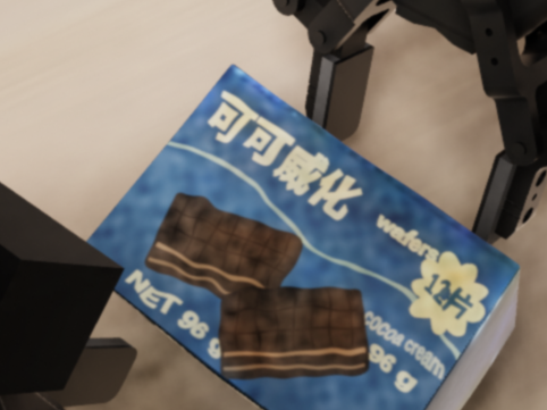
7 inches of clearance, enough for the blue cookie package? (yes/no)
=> yes
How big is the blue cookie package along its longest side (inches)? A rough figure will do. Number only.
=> 5
